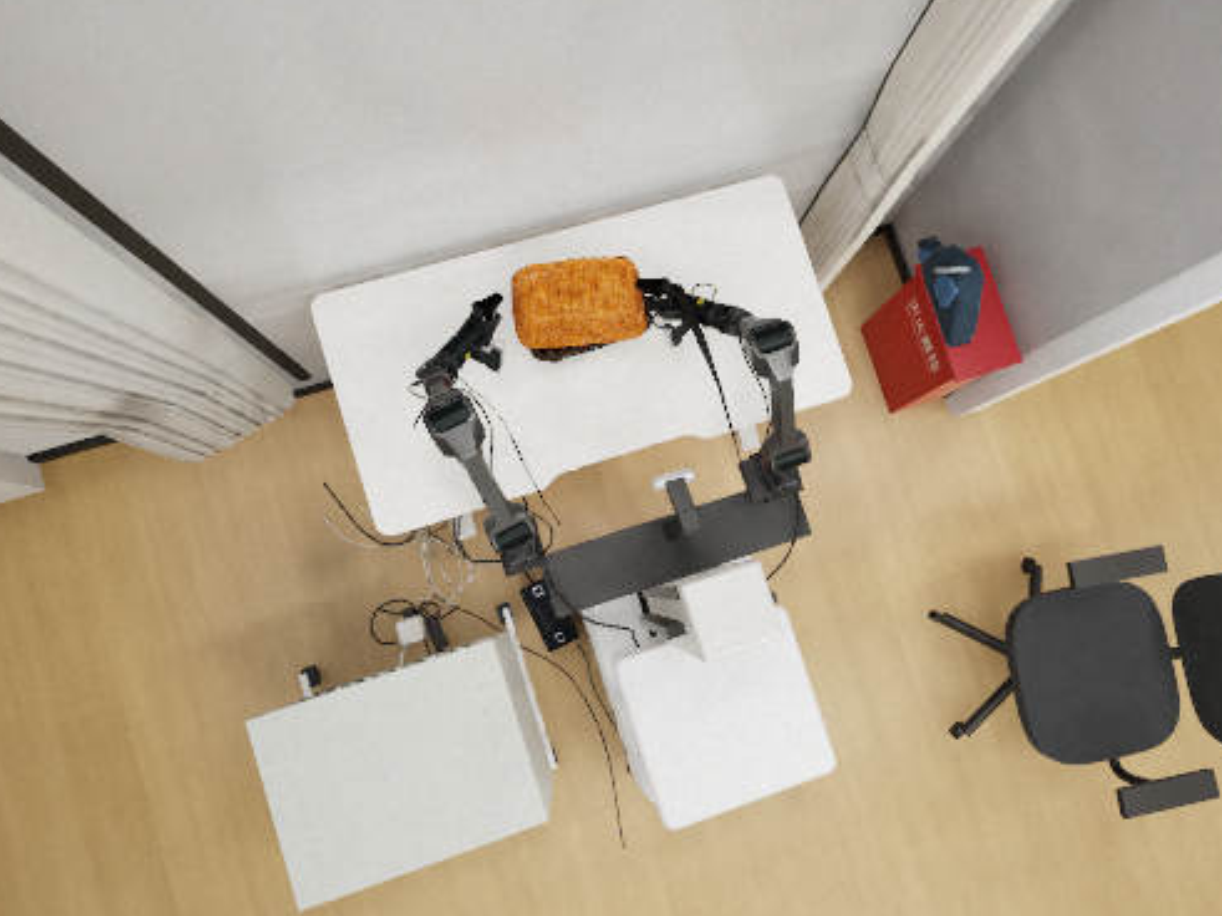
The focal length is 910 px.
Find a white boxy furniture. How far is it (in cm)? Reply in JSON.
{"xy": [461, 733], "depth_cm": 218.5}
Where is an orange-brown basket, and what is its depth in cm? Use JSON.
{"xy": [536, 319], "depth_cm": 200.3}
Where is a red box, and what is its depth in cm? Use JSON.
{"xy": [912, 359], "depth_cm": 276.4}
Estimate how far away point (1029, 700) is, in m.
2.506
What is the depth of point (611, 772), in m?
2.814
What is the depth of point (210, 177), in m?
1.568
